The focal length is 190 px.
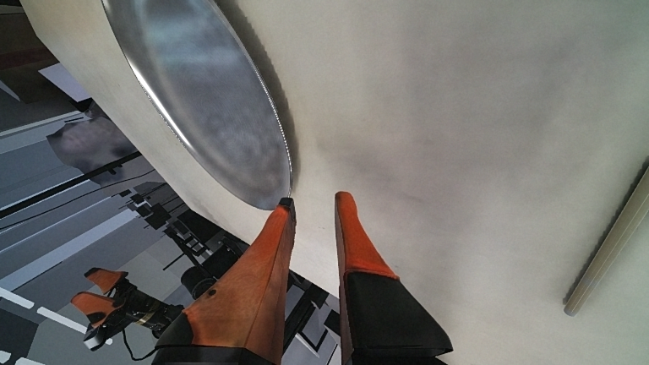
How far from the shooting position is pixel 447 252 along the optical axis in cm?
13.6

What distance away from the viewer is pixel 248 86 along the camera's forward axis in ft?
0.502

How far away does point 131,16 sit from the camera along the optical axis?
186mm

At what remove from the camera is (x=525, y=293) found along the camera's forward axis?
119 millimetres

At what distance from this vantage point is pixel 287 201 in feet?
0.333

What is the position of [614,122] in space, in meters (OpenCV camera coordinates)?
(0.096, -0.020, 0.062)

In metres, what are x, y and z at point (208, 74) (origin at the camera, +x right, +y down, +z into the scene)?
(-0.108, -0.100, 0.175)

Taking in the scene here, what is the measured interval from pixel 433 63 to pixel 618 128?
62 millimetres

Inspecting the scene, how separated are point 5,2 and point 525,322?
4.061 ft

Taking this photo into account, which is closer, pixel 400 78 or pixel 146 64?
pixel 400 78

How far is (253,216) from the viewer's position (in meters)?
0.369

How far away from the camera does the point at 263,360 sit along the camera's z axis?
0.197 feet

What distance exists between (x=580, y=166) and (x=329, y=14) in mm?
123

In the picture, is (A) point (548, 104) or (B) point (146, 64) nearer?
(A) point (548, 104)

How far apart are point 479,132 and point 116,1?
0.316m

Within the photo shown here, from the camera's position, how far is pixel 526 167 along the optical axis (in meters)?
0.082

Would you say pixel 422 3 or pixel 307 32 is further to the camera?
pixel 307 32

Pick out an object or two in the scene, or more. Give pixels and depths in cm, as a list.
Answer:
- metal plate (172, 57): 19.2 cm
